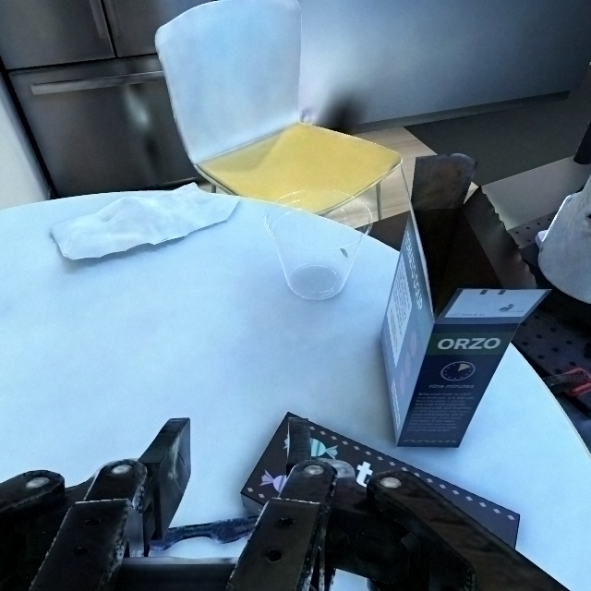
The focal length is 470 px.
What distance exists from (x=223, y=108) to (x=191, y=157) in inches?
7.36

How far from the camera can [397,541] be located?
10.9 centimetres

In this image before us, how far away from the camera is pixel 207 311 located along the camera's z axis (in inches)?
16.73

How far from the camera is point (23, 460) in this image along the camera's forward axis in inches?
12.63

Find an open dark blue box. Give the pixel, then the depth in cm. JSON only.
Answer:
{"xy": [461, 278], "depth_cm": 32.1}

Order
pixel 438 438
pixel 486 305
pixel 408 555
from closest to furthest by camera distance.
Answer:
pixel 408 555 → pixel 486 305 → pixel 438 438

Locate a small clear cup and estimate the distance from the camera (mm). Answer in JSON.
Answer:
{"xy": [319, 259], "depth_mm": 382}

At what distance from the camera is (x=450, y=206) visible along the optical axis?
1.044ft

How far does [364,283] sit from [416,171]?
6.51 inches

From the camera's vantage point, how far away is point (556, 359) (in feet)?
1.895

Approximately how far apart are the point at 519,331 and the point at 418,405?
388 mm

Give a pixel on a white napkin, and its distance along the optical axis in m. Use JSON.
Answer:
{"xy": [103, 227], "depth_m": 0.487}

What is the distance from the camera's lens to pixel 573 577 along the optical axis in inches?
10.50

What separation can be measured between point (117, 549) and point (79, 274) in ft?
1.412

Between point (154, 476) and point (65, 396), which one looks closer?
point (154, 476)

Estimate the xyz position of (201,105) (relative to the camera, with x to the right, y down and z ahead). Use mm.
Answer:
(-247, -499, 1224)

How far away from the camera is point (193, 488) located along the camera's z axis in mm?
306

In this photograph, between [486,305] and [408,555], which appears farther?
[486,305]

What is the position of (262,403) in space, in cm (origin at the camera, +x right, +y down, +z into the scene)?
(-2.5, 8.2, 35.3)

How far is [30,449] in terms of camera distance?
327mm
